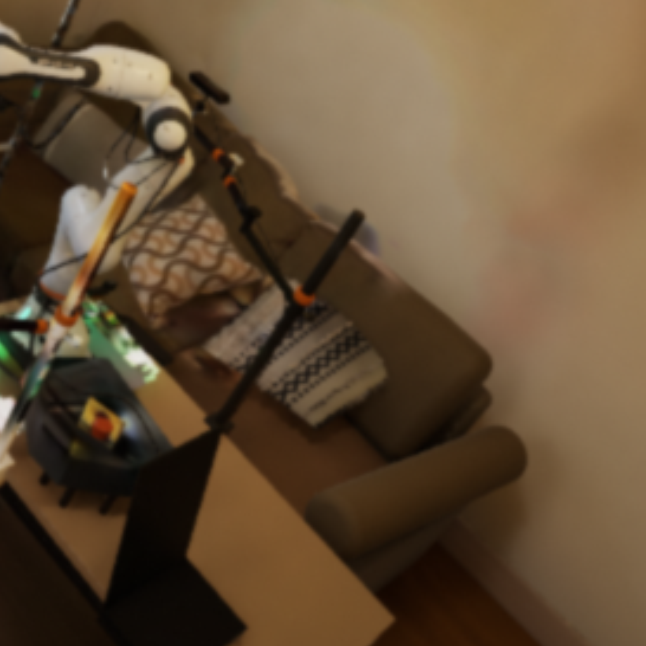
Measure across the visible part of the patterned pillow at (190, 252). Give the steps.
Physical size ≈ 38.8 cm
Edge pixels: (130, 280), (231, 234)
Apparent size = √((231 - 130)² + (280 - 234)²) = 111 px
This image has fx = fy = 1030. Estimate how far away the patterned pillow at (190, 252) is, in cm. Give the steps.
Distance = focal length × physical size / apparent size = 1030 × 38.8 / 111 = 360.0 cm
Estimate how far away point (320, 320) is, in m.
3.33
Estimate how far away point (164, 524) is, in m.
2.09
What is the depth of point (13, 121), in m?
3.97
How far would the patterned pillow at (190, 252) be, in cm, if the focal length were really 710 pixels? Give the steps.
Distance = focal length × physical size / apparent size = 710 × 38.8 / 111 = 248.2 cm
